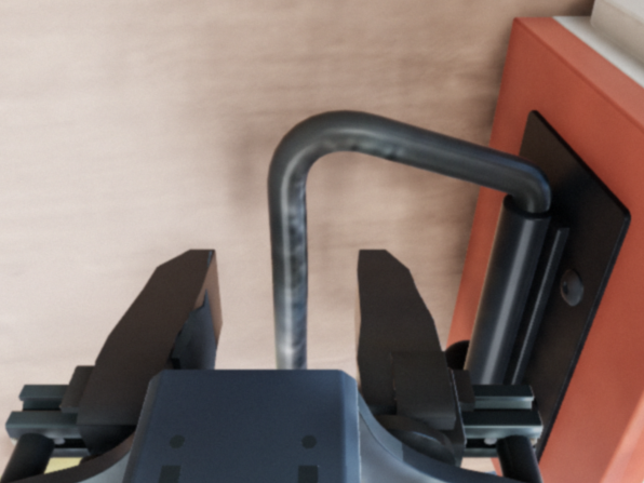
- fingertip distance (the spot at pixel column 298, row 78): 5.1 centimetres
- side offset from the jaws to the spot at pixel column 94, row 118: left by 4.8 centimetres
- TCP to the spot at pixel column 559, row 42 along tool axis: 2.0 centimetres
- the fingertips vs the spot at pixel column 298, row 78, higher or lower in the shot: lower
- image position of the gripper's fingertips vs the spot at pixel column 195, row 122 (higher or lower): lower
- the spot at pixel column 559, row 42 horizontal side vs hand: right
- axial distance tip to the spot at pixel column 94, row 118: 2.5 centimetres
